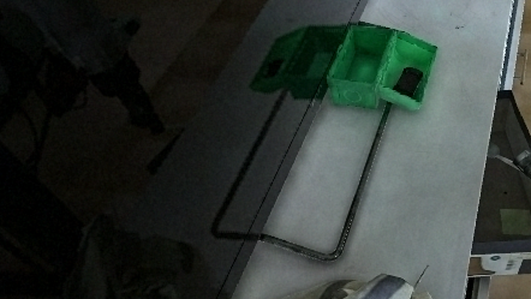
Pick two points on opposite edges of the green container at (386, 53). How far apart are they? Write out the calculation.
Real span ≈ 15.7 cm
Edge pixels: (333, 61), (429, 76)
Span in the image = √((429 − 333)² + (76 − 61)²) = 97 px
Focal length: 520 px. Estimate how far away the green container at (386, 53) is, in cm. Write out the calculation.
Distance = focal length × real span / span in the image = 520 × 15.7 / 97 = 84.2 cm
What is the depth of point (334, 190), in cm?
73.7
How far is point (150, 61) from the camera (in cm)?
43.6
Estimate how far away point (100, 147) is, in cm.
39.3
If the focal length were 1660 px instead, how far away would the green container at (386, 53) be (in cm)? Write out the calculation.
Distance = focal length × real span / span in the image = 1660 × 15.7 / 97 = 268.7 cm
